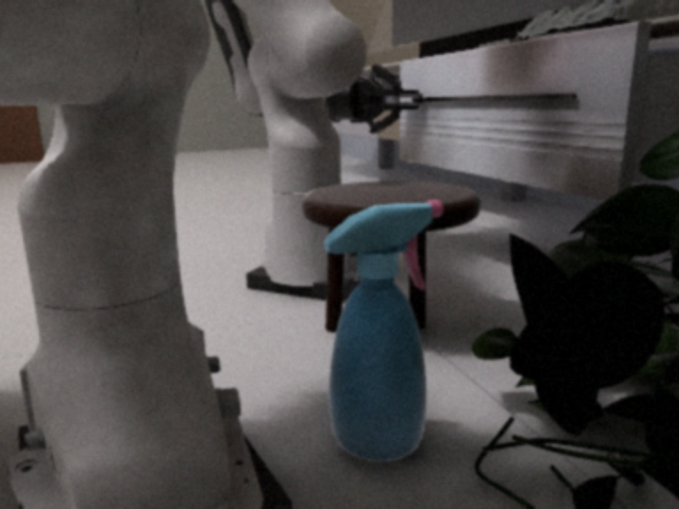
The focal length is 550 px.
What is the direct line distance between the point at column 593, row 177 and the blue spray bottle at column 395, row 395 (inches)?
15.5in
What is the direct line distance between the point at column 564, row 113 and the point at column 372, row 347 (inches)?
17.2in
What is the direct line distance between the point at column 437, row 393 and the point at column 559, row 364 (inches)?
6.6in
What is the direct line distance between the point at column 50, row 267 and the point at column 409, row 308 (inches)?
10.8in
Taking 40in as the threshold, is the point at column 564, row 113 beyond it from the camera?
no
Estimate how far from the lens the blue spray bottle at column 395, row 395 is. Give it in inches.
17.5in
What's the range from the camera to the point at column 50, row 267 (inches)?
14.3in
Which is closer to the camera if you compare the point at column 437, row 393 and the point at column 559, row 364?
the point at column 559, row 364
